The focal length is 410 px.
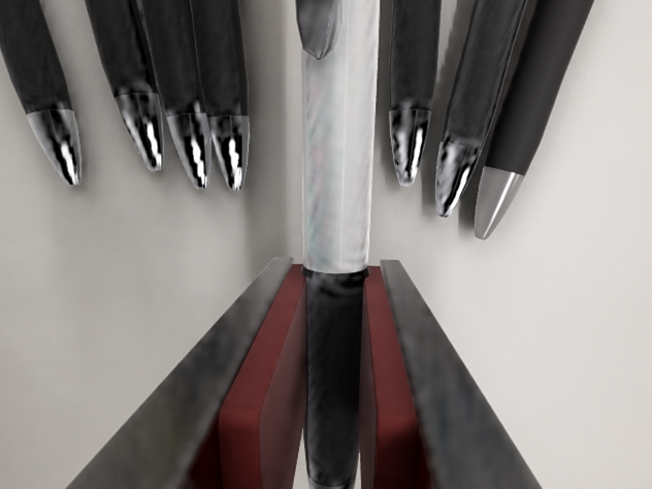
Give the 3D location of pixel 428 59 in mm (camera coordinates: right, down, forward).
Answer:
(21, -38, 86)

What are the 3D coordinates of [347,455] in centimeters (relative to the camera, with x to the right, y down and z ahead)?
(0.4, 3.6, 6.7)

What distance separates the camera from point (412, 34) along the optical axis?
8.5cm

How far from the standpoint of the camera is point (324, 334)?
0.06 meters

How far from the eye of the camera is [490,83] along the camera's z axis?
8.6cm

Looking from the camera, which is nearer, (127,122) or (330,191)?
(330,191)

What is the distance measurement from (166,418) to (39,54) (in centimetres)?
9.7

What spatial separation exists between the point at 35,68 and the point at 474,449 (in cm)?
11.1

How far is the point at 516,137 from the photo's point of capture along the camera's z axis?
0.09m

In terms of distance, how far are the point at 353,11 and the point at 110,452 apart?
5.2 cm

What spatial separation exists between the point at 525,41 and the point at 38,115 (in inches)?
4.22

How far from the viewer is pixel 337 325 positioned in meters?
0.06

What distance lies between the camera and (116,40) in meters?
0.09

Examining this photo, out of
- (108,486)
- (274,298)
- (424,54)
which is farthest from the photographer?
(424,54)

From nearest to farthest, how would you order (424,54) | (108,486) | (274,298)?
(108,486)
(274,298)
(424,54)

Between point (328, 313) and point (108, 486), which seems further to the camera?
point (328, 313)

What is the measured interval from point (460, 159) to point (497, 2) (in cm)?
3.1

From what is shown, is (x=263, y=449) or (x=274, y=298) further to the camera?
(x=274, y=298)

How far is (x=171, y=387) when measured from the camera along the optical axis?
0.03 metres

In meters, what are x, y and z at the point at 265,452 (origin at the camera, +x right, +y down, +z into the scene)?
(-0.005, 0.017, 0.033)

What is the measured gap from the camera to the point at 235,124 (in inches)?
3.64

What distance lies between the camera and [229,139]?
0.305ft
